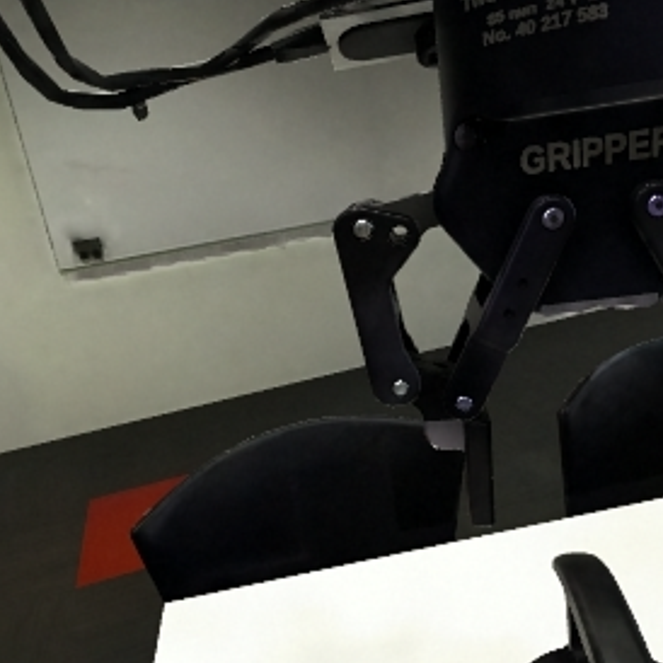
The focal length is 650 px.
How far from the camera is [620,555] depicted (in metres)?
0.68

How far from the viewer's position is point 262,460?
2.993ft

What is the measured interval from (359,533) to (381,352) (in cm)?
83.6

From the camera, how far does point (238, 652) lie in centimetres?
62.0

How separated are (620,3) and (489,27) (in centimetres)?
2.7

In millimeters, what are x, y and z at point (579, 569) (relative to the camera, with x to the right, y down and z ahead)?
(91, 89, 236)

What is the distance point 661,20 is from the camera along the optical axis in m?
0.14

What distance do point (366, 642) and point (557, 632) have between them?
0.18m

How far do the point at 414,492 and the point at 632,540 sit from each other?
1.088 ft

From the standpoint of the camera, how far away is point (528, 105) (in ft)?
0.50

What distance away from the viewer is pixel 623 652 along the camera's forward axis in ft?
0.64

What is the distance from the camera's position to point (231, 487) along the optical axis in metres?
0.89

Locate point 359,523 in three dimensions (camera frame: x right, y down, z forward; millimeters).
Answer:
(41, 293, 965)

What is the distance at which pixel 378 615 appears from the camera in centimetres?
64.1

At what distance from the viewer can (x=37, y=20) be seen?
6.12 inches

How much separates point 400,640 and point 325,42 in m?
0.54

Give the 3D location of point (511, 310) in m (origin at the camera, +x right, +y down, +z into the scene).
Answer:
(0.049, -0.005, 0.178)
